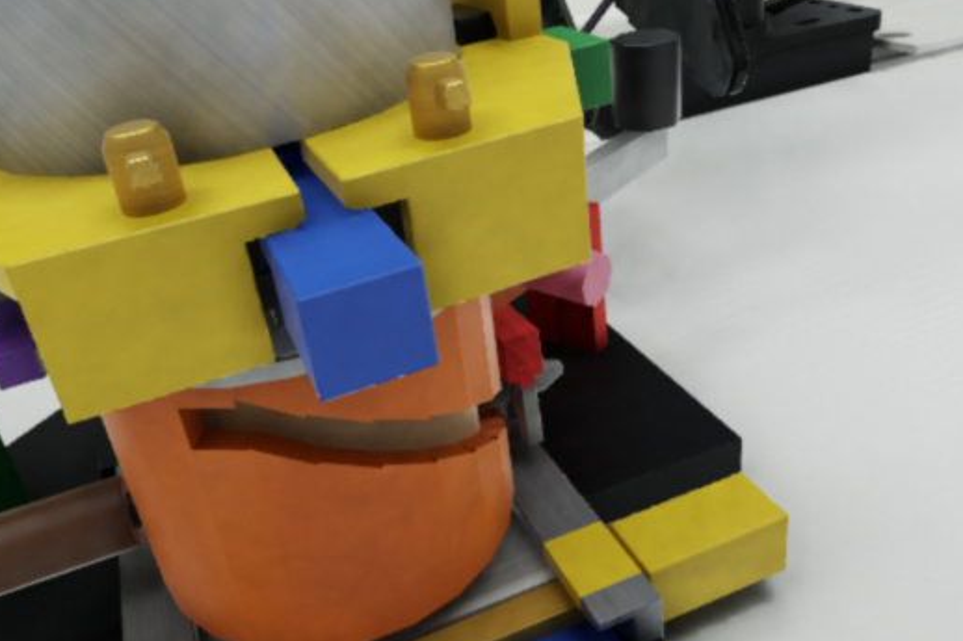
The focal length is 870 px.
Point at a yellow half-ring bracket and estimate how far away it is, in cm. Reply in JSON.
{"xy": [454, 177], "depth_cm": 11.1}
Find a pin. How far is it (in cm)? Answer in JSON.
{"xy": [34, 532], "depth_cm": 17.2}
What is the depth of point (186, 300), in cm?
10.4
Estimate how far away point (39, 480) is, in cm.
24.3
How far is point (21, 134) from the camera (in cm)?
12.1
